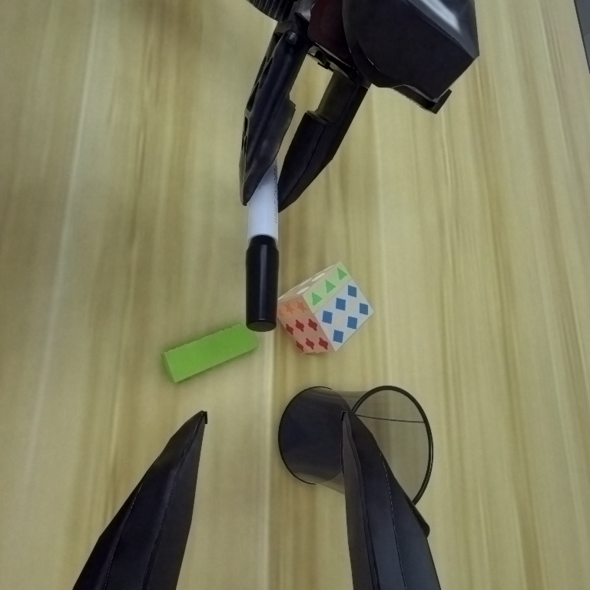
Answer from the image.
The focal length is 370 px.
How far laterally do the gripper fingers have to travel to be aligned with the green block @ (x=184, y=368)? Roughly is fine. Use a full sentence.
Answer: Measured sideways from the fingers, the position of the green block is 7 centimetres left.
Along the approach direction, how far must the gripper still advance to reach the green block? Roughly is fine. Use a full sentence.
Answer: Along the tool axis, the green block sits beyond the tool tip by 11 centimetres.
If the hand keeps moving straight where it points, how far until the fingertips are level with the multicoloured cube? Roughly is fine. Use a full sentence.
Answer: The forward offset of the multicoloured cube from the gripper's fingertips along the gripper's pointing direction is 17 centimetres.
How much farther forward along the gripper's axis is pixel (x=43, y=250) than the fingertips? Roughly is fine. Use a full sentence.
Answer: Looking down the gripper's axis, the fingertips are behind pixel (x=43, y=250) by 15 centimetres.
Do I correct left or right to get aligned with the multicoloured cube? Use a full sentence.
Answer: To reach the multicoloured cube, the hand has to go right.
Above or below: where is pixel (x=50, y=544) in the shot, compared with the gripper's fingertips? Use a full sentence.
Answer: In the shot, pixel (x=50, y=544) is below the gripper's fingertips.
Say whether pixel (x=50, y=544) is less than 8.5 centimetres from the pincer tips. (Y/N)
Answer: N.
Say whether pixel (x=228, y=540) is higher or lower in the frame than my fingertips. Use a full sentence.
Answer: In the frame, pixel (x=228, y=540) appears lower than the fingertips.
